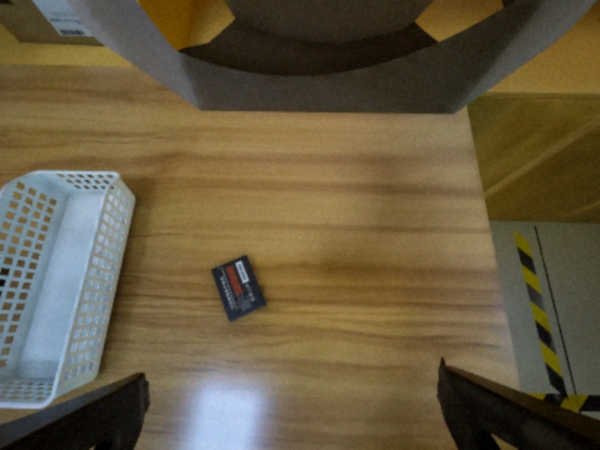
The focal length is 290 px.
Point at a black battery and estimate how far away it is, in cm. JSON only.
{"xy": [226, 276], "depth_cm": 37.7}
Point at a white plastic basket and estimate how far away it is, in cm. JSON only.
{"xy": [74, 269], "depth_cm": 38.8}
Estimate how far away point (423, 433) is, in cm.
32.7
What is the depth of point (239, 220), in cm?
41.1
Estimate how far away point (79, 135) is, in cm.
45.9
